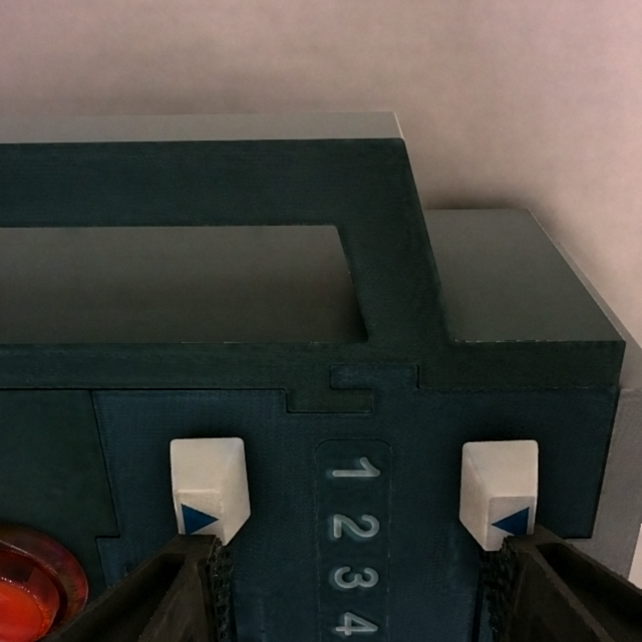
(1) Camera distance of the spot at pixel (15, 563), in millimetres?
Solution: ~151 millimetres.
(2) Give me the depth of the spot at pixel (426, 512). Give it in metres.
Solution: ~0.149 metres.
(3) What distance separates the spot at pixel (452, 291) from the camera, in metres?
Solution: ~0.149 metres.
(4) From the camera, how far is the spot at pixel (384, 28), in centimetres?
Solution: ~18.1 centimetres.
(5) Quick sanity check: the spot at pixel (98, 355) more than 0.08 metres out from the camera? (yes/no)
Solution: Yes.
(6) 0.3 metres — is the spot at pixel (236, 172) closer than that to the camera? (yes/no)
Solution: Yes.
